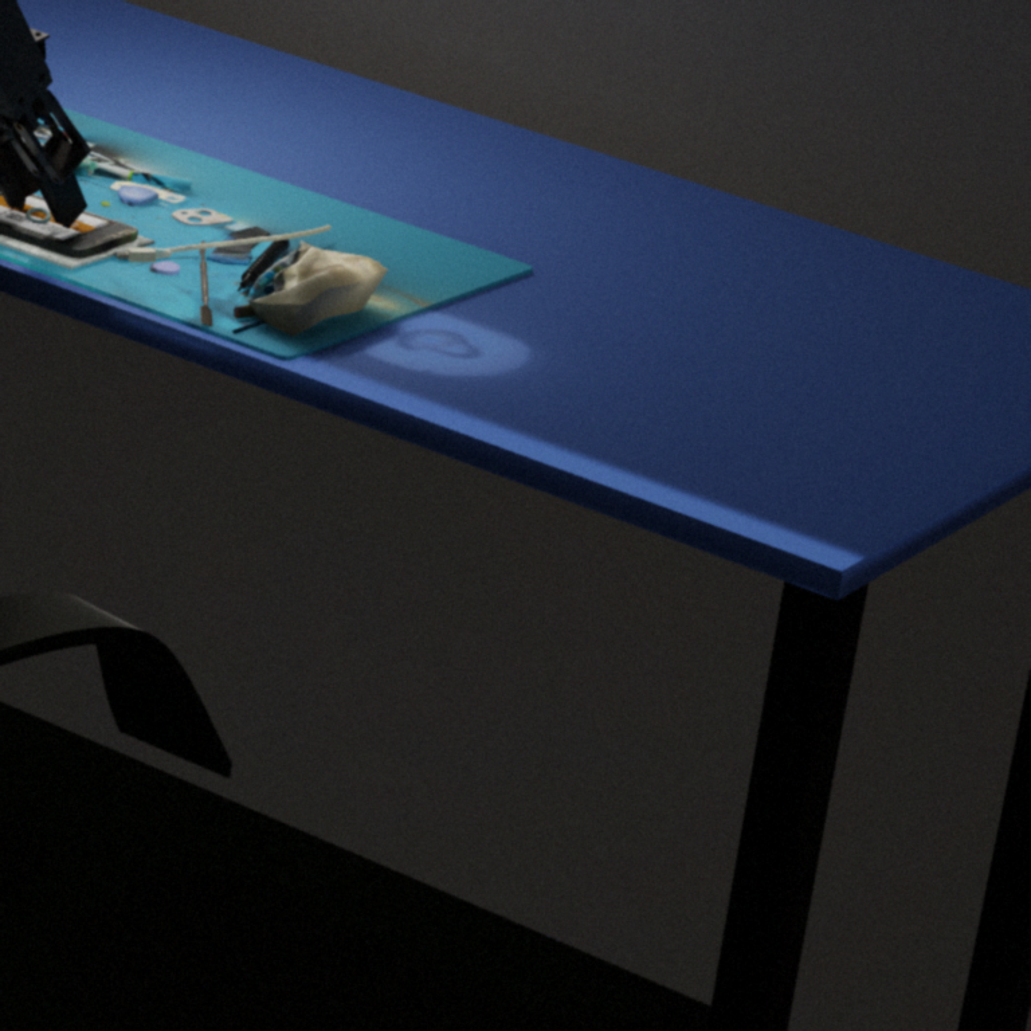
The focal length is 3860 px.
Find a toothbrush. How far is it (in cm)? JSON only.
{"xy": [86, 165], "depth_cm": 282.9}
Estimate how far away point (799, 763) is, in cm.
249.0
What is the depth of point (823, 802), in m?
2.53
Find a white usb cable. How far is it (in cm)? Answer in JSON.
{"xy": [132, 253], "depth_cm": 267.4}
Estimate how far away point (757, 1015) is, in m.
2.56
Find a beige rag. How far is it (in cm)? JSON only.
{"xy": [314, 294], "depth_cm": 257.8}
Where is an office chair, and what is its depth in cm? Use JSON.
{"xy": [42, 619], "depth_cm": 243.4}
